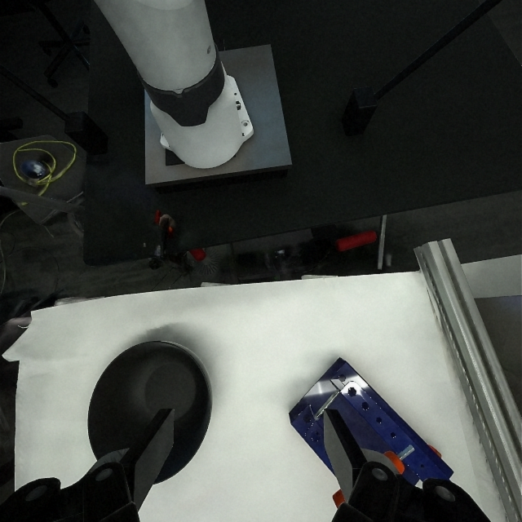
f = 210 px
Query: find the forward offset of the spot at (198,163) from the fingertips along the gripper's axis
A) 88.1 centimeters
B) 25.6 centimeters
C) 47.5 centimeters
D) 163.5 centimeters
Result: B
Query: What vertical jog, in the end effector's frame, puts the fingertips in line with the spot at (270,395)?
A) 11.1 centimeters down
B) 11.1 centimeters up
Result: A
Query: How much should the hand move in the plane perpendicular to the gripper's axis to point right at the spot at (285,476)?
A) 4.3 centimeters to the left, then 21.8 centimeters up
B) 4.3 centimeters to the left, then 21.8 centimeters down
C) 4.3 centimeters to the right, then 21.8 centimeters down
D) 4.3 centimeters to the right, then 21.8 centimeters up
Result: C
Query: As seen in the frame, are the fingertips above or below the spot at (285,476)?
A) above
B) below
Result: A
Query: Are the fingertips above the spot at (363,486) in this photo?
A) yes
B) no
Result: A
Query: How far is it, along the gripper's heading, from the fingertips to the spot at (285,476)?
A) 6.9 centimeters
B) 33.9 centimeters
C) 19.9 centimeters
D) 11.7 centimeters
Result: C
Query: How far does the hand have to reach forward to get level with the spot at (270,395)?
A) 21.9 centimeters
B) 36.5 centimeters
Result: A
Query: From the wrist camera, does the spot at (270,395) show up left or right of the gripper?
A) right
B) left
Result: A
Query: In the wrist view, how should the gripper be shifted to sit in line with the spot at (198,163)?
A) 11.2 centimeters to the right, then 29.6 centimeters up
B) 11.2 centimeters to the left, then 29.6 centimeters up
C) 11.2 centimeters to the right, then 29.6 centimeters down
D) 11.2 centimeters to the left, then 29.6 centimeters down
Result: B
